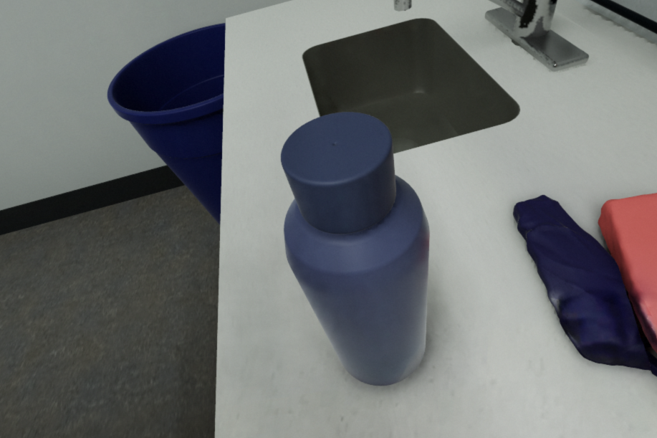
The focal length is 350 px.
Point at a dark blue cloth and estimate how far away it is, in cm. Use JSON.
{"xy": [592, 291], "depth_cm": 26.8}
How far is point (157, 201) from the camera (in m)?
1.833
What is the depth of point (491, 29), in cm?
58.0
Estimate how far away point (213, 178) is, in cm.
117.5
